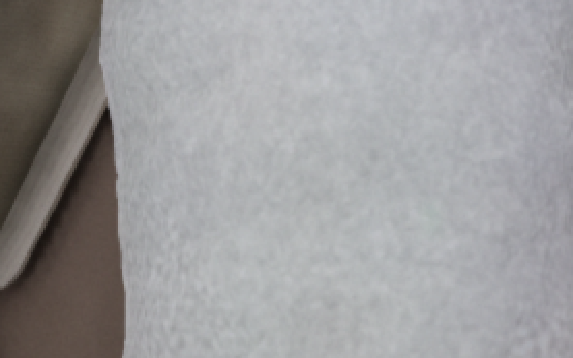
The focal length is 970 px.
distance from camera to the surface at [65, 251]?
Options: 24.8 centimeters | 99.4 centimeters | 49.6 centimeters
24.8 centimeters
distance from camera to the surface at [315, 131]?
Options: 6.0 centimeters | 12.5 centimeters
12.5 centimeters
distance from camera to the surface at [431, 92]?
Options: 8.6 centimeters | 12.2 centimeters | 6.0 centimeters
12.2 centimeters
distance from camera to the surface at [431, 162]?
Options: 12.2 centimeters | 24.8 centimeters | 6.0 centimeters
12.2 centimeters
distance from camera to the surface at [249, 276]?
Options: 12.8 centimeters | 8.4 centimeters
12.8 centimeters
distance from camera to the surface at [478, 214]?
Options: 12.1 centimeters | 7.3 centimeters
12.1 centimeters
What's the z-distance of the surface at [100, 224] from the camera?
Options: 11.5 centimeters | 24.3 centimeters | 5.4 centimeters | 51.5 centimeters
24.3 centimeters
